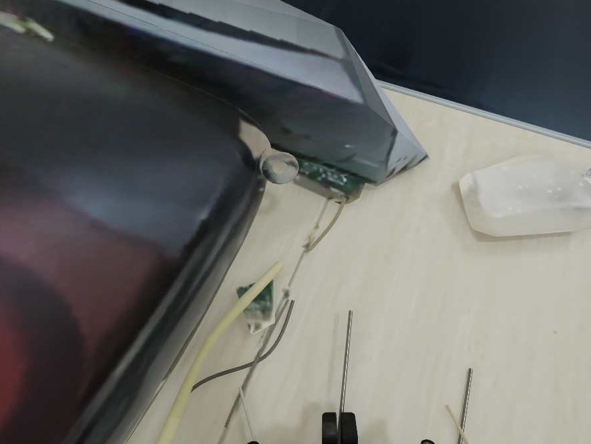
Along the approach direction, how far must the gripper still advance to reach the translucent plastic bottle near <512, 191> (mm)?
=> Along the tool axis, the translucent plastic bottle near <512, 191> sits beyond the tool tip by 79 millimeters.
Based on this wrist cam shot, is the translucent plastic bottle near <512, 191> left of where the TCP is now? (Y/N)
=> N
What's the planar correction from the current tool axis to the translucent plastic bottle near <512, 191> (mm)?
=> To line the gripper up with the translucent plastic bottle near <512, 191> in its own frame, it should move 136 millimeters to the right and 130 millimeters up.
